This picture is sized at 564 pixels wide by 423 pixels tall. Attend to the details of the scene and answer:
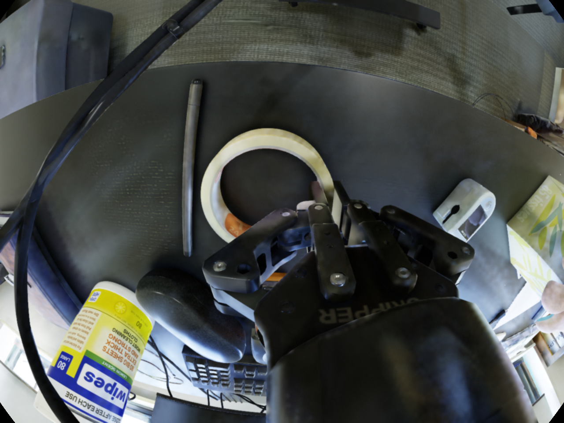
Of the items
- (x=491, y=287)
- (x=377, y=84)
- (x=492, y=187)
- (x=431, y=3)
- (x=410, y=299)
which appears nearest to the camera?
(x=410, y=299)

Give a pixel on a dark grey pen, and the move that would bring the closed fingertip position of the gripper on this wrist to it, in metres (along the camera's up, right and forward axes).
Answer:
[188,172], offset (0.017, -0.104, -0.001)

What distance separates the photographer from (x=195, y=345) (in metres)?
0.241

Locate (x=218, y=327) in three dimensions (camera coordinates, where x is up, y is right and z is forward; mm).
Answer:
(-132, -72, 238)

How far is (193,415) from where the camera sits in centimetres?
27.5

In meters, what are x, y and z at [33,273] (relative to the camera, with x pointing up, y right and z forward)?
(-0.091, -0.362, 0.195)

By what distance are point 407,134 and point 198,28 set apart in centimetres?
87.8

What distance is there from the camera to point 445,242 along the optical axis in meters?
0.096

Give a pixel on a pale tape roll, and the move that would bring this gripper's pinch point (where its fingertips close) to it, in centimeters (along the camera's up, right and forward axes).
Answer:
[290, 140], offset (3.0, -2.6, -3.3)

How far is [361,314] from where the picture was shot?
0.070 m

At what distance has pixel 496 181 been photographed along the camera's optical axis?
0.594 ft

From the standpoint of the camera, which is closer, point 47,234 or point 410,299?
point 410,299

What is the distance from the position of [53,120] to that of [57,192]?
0.088m

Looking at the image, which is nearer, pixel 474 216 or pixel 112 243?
pixel 474 216

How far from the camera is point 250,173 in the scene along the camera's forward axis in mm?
182

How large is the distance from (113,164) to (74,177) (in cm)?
6.5

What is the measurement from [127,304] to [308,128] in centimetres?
29.5

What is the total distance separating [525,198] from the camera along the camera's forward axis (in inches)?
7.50

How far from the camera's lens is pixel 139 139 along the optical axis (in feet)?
0.537
